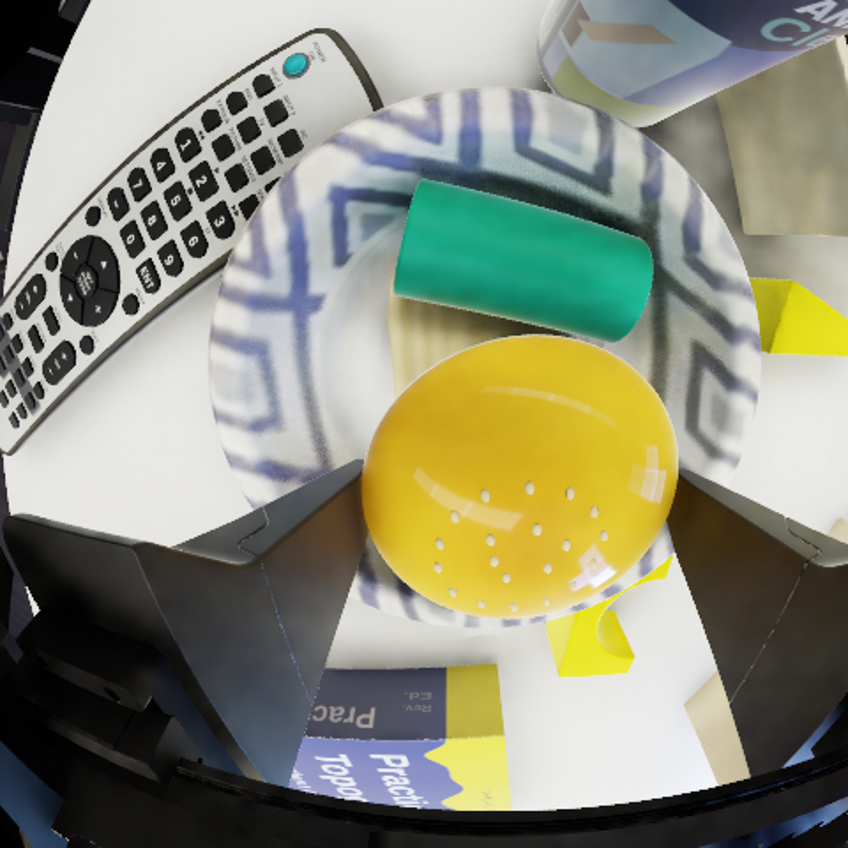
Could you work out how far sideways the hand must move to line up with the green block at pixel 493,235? left: 0.6 centimeters
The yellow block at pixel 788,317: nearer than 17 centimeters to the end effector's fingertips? yes
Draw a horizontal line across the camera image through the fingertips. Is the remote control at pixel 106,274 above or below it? above
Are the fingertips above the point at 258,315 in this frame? no
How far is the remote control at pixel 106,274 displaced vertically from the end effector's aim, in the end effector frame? up: 5.8 centimeters
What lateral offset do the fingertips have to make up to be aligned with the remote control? left: 12.3 centimeters
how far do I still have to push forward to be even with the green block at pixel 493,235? 1.0 centimeters
